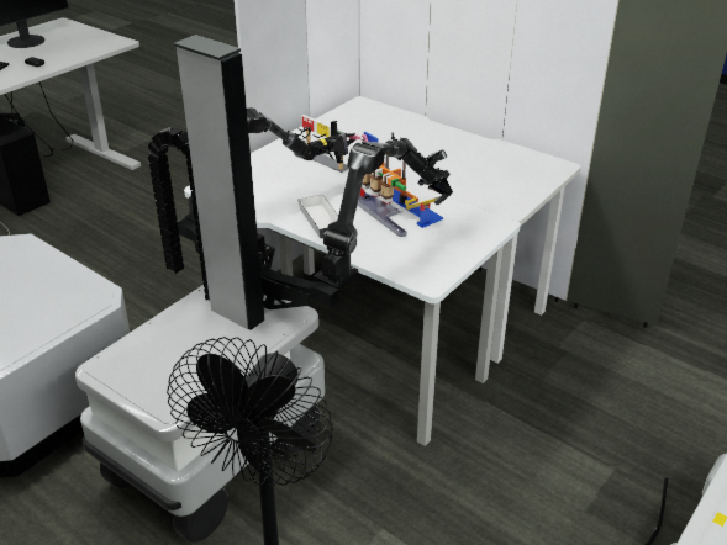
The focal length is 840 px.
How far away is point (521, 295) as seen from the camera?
3.989 m

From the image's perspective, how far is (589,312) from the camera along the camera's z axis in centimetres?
388.1

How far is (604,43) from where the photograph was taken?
3.219 m

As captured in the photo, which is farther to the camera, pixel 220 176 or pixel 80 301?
pixel 80 301

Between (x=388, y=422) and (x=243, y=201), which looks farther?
(x=388, y=422)

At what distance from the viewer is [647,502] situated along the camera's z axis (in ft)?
9.753

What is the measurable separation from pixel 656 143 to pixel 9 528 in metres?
2.776

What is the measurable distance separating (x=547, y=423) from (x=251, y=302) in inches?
51.24

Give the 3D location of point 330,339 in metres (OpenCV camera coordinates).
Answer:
(-0.147, 0.297, 3.708)

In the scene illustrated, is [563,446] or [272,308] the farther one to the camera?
[563,446]

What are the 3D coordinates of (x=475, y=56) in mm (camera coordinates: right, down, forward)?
(481, -928, 3601)

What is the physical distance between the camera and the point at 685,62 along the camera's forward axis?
311.4cm

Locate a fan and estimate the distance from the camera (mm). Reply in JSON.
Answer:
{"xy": [275, 387], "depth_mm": 1842}

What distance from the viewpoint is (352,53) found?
3993 millimetres

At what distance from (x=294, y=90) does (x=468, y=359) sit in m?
1.404

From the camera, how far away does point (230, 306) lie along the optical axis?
2.834 meters

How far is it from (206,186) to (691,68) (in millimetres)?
1845

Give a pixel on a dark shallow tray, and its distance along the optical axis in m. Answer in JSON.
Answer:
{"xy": [384, 210], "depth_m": 3.154}

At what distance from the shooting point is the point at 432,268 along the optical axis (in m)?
2.851
